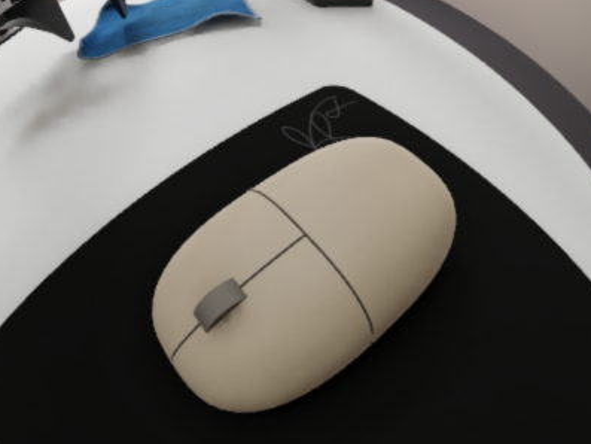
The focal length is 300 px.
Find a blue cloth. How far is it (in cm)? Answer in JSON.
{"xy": [171, 23], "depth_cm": 20.8}
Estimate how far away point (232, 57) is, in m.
0.175
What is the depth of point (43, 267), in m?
0.098
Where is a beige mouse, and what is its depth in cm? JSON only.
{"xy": [271, 344], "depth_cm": 6.5}
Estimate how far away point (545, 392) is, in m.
0.079
